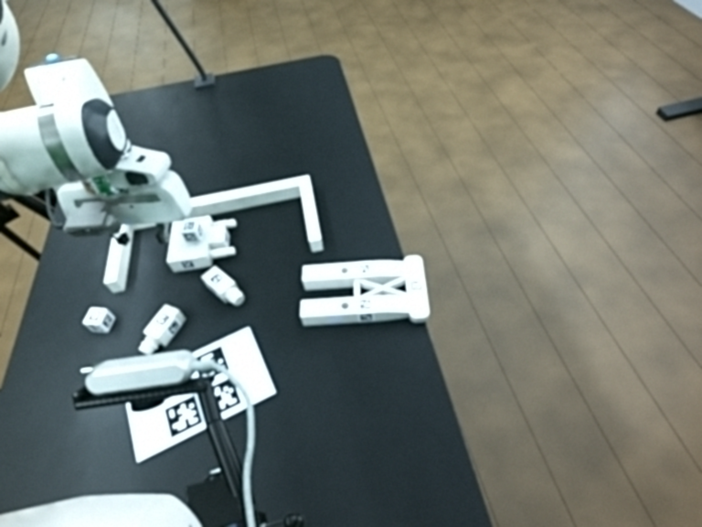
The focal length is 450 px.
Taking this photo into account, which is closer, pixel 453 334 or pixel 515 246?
pixel 453 334

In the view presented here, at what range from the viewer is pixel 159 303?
799 mm

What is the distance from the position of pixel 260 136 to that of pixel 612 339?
1250 mm

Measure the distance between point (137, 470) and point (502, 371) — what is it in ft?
3.639

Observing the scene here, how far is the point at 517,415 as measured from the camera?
1.337m

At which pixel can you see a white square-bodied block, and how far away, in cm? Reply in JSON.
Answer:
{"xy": [170, 318], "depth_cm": 74.1}

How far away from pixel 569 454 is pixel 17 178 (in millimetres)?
1397

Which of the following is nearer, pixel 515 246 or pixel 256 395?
pixel 256 395

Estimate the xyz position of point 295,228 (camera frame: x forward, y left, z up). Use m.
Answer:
(0.875, 0.108, 0.068)

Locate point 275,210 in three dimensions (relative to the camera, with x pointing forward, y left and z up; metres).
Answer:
(0.909, 0.152, 0.106)

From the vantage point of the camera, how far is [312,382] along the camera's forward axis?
68.4 centimetres

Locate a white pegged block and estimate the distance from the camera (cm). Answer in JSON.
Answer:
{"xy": [217, 231], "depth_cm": 84.6}

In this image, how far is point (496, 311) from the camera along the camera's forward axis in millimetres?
1550

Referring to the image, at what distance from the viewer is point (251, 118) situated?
1105 millimetres

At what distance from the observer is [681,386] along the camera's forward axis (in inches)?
52.87

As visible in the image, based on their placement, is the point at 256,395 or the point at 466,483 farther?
the point at 256,395

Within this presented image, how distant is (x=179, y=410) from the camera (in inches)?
26.58

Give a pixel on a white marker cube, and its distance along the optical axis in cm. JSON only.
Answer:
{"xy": [103, 322], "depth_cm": 76.0}

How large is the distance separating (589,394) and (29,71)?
1509 mm

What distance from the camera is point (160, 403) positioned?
387 millimetres
